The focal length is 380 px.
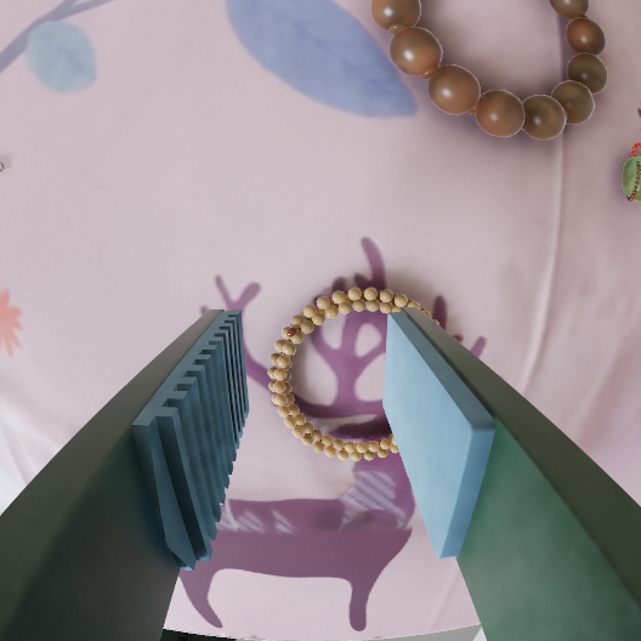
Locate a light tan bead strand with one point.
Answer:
[323, 302]

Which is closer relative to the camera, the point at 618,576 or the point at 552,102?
the point at 618,576

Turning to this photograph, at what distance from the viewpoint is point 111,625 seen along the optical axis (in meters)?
0.022

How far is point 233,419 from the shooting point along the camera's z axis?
0.068m

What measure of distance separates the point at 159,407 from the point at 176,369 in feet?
0.035

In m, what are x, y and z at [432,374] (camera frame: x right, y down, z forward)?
(0.015, 0.007, 0.049)

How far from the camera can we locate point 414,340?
6.1cm

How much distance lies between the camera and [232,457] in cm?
6.6

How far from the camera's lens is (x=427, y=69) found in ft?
0.307

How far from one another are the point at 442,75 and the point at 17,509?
0.417 ft

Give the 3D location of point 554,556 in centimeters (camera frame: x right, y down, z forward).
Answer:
(1.9, 1.9, 2.2)

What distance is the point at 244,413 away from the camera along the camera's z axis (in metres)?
0.079

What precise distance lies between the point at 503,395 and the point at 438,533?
0.067 ft

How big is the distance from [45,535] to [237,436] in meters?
0.052

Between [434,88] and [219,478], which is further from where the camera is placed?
[434,88]

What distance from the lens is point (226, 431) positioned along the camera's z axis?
0.200 feet

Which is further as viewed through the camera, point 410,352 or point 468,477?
point 410,352

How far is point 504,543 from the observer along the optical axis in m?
0.031
